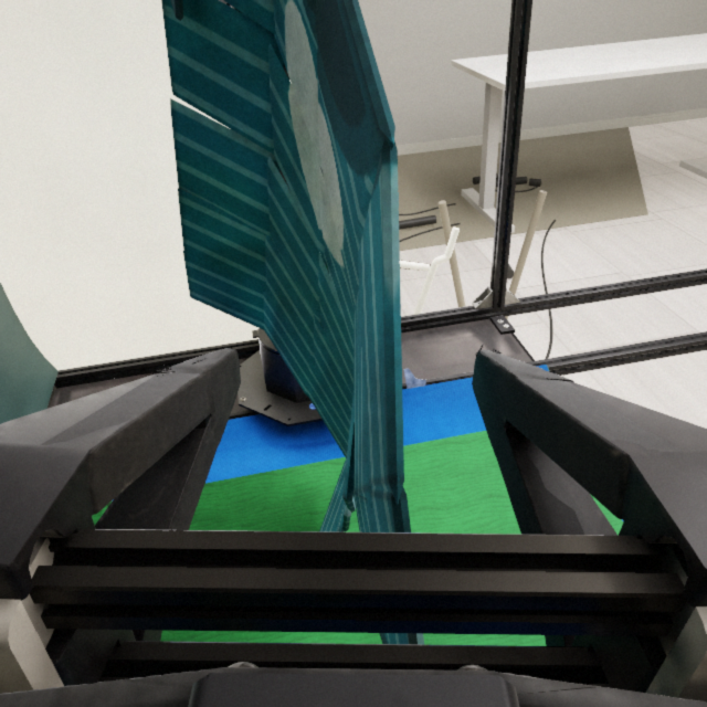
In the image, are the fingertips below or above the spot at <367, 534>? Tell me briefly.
The fingertips appear above the spot at <367, 534> in the image.
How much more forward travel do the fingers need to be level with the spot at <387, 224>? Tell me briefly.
Around 11 mm forward.
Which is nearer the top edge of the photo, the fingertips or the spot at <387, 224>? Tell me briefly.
The spot at <387, 224> is nearer the top of the photo than the fingertips.
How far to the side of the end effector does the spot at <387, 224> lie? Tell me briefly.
8 mm to the right, more or less.
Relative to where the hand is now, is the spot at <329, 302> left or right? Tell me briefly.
Left.
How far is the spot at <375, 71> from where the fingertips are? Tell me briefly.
About 74 mm straight-line.
